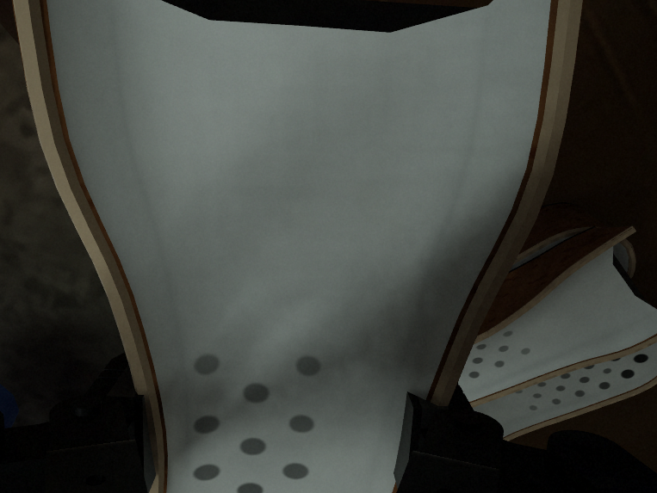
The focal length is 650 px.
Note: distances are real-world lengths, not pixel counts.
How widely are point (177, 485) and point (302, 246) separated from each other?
6.5 cm

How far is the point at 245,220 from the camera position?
4.53 inches

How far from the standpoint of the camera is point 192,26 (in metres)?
0.102

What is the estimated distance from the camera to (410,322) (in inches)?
4.82

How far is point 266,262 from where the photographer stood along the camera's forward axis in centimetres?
11.8

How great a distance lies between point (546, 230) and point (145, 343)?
30.3cm

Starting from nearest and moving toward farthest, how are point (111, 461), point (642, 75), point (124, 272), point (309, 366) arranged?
1. point (111, 461)
2. point (124, 272)
3. point (309, 366)
4. point (642, 75)

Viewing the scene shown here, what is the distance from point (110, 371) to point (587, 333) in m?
0.297

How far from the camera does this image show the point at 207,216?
0.113m

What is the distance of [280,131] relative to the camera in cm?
11.0

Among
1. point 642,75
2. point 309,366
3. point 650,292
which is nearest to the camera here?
point 309,366

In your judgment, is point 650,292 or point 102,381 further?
point 650,292

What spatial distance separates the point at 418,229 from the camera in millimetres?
116

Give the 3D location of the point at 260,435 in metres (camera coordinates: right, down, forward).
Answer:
(-0.015, 0.041, 0.139)

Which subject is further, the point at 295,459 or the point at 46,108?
the point at 295,459

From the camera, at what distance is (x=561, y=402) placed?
444mm

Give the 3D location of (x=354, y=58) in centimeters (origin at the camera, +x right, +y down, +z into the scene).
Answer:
(0.4, -3.0, 10.7)

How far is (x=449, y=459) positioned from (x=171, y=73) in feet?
0.236

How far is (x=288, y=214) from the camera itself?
0.379ft

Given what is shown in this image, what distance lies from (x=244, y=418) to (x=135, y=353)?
1.30 inches

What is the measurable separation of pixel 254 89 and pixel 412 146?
1.10 inches

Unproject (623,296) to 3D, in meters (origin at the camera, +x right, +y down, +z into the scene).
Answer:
(0.157, 0.027, 0.356)

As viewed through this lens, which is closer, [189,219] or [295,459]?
[189,219]
